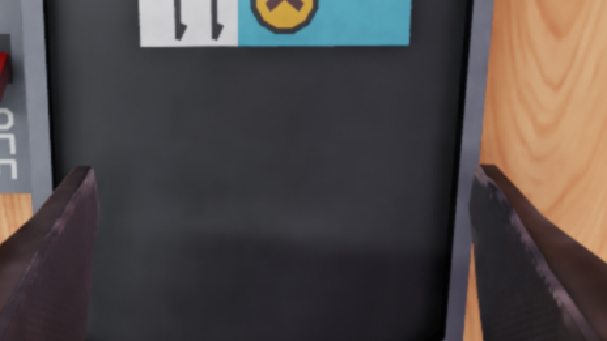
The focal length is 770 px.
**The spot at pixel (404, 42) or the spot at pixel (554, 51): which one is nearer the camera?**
The spot at pixel (404, 42).

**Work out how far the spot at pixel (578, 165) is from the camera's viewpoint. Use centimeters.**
About 29.6 cm.

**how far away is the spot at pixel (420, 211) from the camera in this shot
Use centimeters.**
About 23.8 cm.

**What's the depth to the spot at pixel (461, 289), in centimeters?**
About 24.0 cm.

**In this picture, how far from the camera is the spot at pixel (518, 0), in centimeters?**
About 27.6 cm.

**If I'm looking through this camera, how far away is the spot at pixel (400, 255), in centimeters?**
About 24.1 cm.

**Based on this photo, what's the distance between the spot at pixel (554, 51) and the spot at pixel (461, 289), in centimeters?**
About 10.0 cm.

